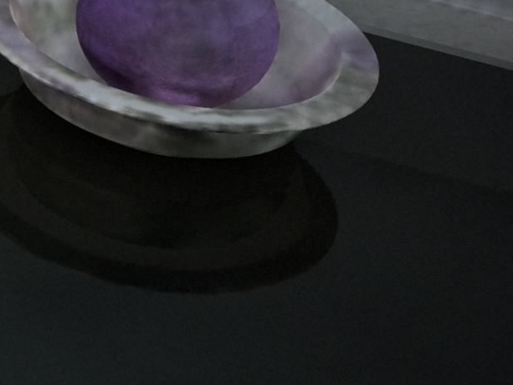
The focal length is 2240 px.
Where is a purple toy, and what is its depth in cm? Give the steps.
Position in the image: (221, 46)
Endpoints: (78, 0), (278, 40)
Size in the image = √((278 - 78)² + (40 - 0)²) = 204 px
Actual size ≈ 7.9 cm
Depth = focal length · actual size / size in the image = 2240 · 7.9 / 204 = 86.7 cm
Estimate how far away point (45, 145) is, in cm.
85.0
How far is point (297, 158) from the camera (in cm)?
87.7
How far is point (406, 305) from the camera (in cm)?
79.3
